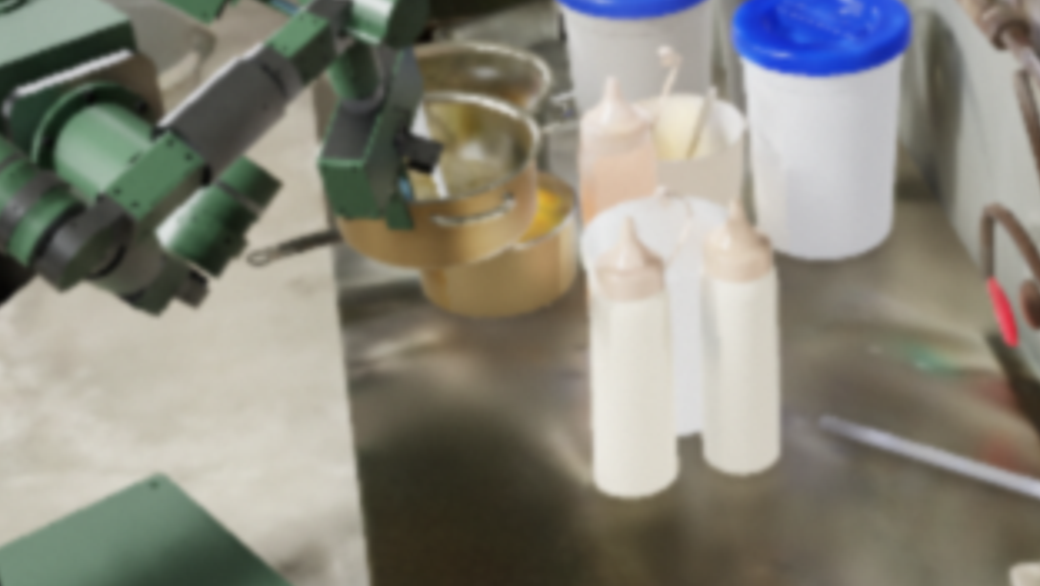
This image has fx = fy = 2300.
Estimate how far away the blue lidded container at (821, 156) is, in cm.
234.7
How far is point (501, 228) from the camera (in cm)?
212.2
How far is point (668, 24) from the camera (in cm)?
240.2
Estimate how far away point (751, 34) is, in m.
2.287
